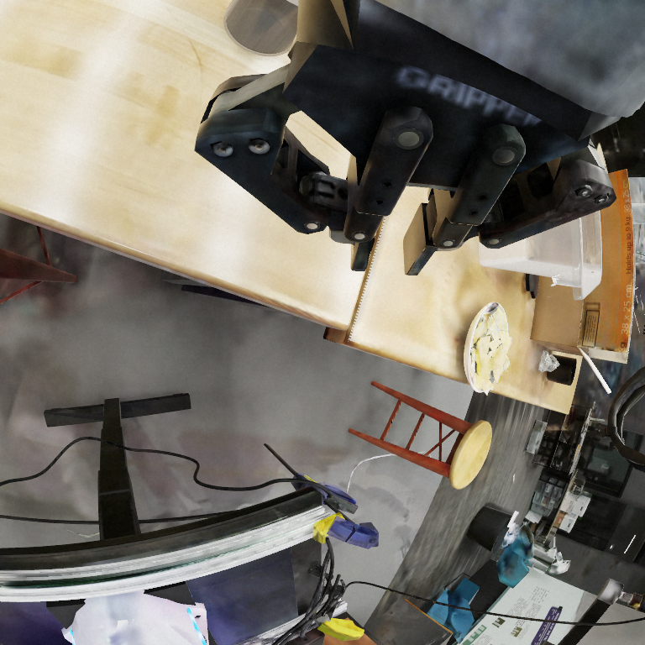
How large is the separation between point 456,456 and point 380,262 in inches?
44.77

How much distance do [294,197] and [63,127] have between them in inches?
7.63

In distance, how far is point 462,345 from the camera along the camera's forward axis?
436 mm

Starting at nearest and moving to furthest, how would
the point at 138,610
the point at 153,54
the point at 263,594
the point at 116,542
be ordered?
the point at 153,54 < the point at 138,610 < the point at 116,542 < the point at 263,594

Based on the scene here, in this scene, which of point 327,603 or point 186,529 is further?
point 327,603

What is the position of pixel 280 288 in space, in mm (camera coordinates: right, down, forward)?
(-33, -27, 257)

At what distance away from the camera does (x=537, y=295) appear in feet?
2.034

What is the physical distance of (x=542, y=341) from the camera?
23.63 inches

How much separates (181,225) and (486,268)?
436mm

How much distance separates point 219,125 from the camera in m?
0.067

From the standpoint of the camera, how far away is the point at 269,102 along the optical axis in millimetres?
67

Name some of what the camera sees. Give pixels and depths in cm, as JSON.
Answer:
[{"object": "wooden stool", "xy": [13, 264], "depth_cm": 41.7}, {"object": "plate", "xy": [475, 322], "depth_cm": 40.3}, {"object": "chips", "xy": [481, 344], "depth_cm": 42.3}]

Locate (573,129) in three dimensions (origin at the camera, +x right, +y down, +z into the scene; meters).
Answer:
(0.037, -0.028, 0.031)

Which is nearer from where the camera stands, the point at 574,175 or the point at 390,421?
the point at 574,175

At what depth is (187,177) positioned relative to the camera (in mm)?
200

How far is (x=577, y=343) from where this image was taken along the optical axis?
52.9 cm

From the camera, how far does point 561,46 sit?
1.9cm

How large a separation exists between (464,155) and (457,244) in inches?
1.98
